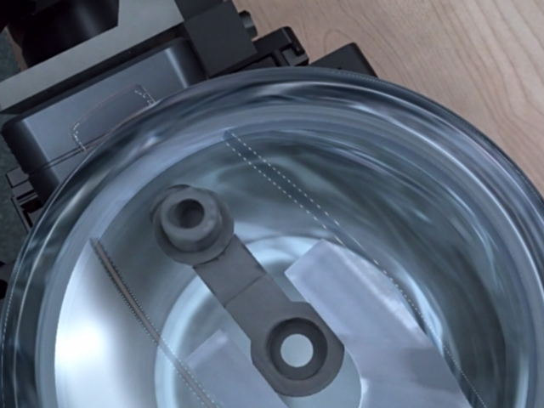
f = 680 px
Check whether the distance from the camera to point (83, 185) exceeds 4.7cm. Yes or no?
Answer: Yes.
How much distance lies between point (83, 185) and point (189, 132), point to point?
Answer: Approx. 1.9cm.
Next, the distance between point (310, 252) and point (392, 28).
Answer: Approx. 21.2cm.
Point (125, 127) is how far from the camera?
Answer: Approx. 10.5cm.
Need depth of point (392, 28) from the camera.
Answer: Approx. 29.6cm.
